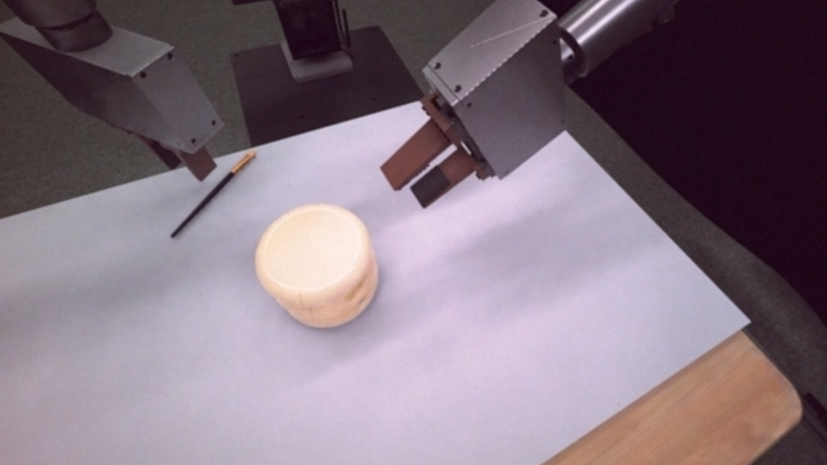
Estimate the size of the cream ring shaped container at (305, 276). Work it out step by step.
Actual size ≈ 12.3 cm
Opposite edges: (276, 219), (366, 306)
Size in pixels = √((366 − 276)² + (306 − 219)²) = 125 px
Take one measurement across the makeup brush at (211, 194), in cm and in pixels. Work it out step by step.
Actual size ≈ 15.2 cm
Opposite edges: (171, 237), (253, 151)
Size in pixels = √((253 − 171)² + (237 − 151)²) = 119 px
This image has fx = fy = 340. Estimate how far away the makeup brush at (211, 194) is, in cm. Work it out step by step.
Distance from the camera = focal length × actual size ÷ size in pixels = 340 × 15.2 ÷ 119 = 43.4 cm
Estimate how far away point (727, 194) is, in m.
1.158
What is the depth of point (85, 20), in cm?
27.2
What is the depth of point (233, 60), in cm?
98.5
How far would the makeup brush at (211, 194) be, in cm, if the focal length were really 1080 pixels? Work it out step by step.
Distance from the camera = focal length × actual size ÷ size in pixels = 1080 × 15.2 ÷ 119 = 137.9 cm
